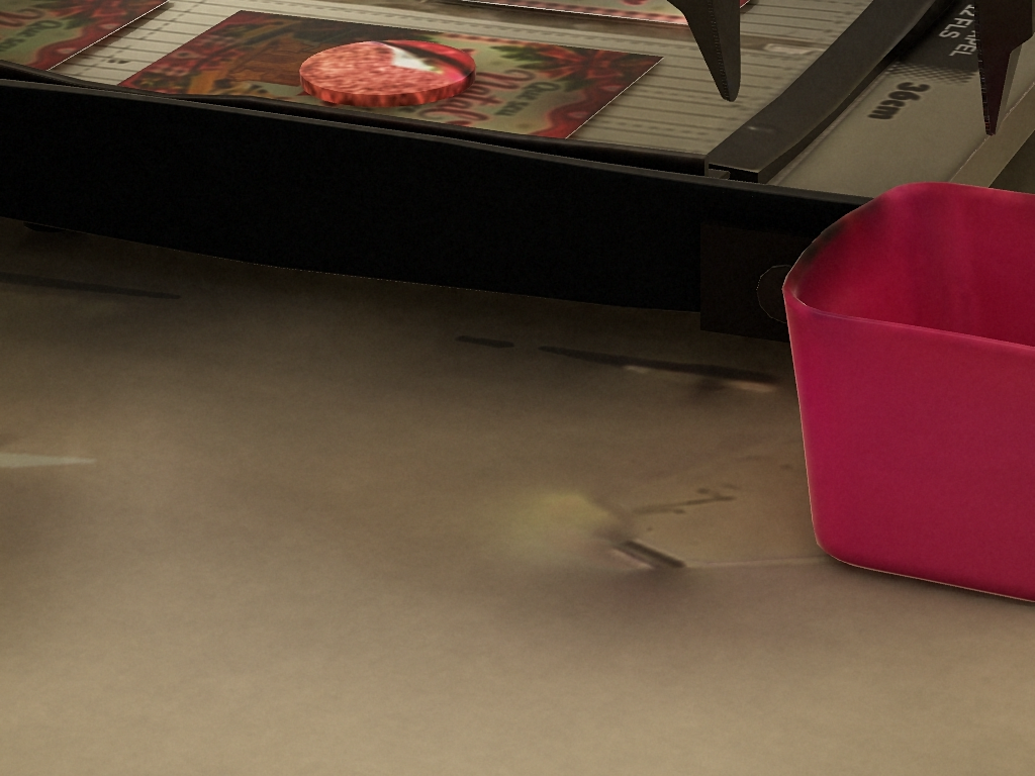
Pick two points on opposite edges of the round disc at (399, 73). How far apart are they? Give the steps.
Actual span ≈ 5.3 cm
Edges: (300, 73), (476, 73)
Span in the image = 476 − 300 = 176 px
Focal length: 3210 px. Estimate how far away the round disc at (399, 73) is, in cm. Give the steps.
Depth = focal length × actual span / span in the image = 3210 × 5.3 / 176 = 96.7 cm
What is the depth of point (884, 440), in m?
0.733
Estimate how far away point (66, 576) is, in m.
0.764
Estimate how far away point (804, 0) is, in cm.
104.2
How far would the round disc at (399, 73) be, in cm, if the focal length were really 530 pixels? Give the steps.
Depth = focal length × actual span / span in the image = 530 × 5.3 / 176 = 16.0 cm
